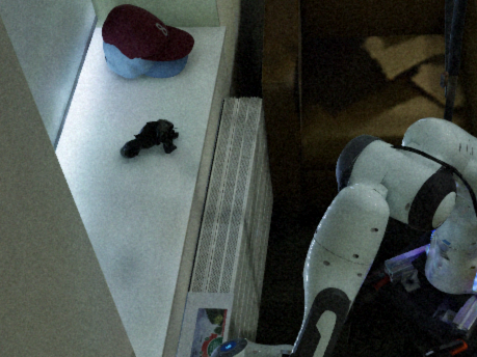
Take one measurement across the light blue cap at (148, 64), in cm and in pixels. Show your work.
Real span: about 23.0 cm
Edge pixels: (105, 58), (182, 70)
Span in pixels = sqrt((182 - 105)^2 + (70 - 58)^2) = 78 px
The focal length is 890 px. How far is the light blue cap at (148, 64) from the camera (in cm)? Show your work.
Distance from the camera = focal length * real span / span in pixels = 890 * 23.0 / 78 = 262.4 cm
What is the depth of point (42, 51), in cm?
226.1
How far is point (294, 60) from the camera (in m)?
2.682
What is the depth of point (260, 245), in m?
2.783
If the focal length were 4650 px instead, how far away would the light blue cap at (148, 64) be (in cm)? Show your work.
Distance from the camera = focal length * real span / span in pixels = 4650 * 23.0 / 78 = 1371.2 cm
